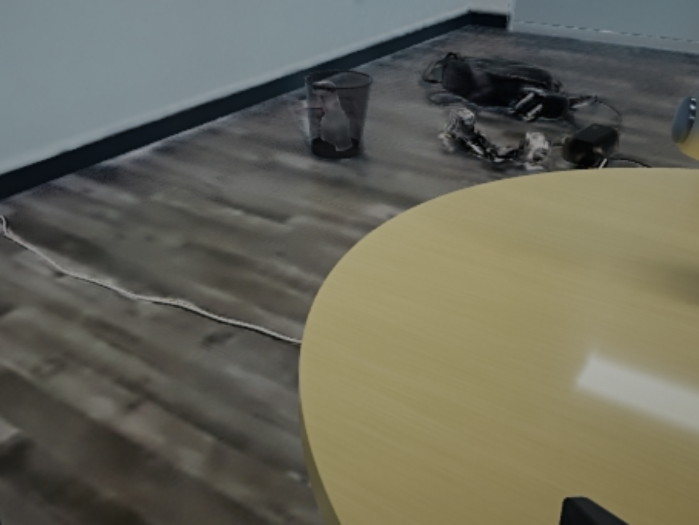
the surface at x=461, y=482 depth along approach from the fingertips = 18 centimeters.
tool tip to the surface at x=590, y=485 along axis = 18 centimeters.
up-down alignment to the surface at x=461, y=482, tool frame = 15 centimeters down.
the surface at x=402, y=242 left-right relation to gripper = Right.
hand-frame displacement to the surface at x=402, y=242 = 10 centimeters right, then 15 centimeters down, then 41 centimeters forward.
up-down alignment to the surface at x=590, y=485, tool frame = 15 centimeters down.
